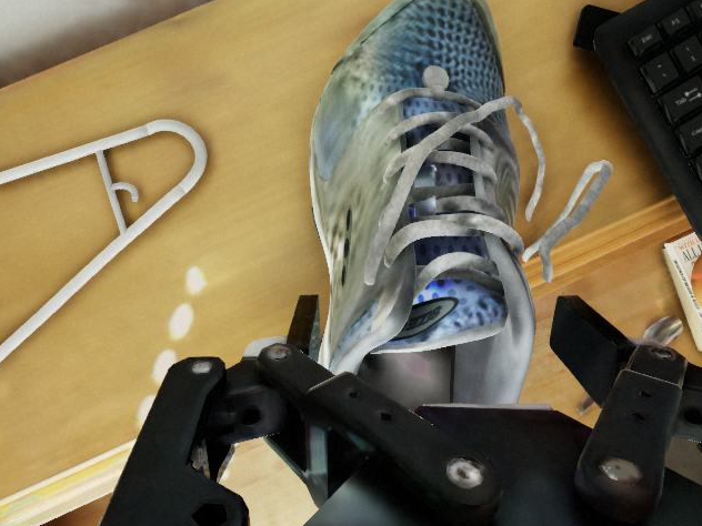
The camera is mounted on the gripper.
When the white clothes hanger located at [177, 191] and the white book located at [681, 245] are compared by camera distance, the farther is the white book.
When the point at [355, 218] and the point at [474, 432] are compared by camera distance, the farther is the point at [355, 218].
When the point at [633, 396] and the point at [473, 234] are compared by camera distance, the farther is the point at [473, 234].
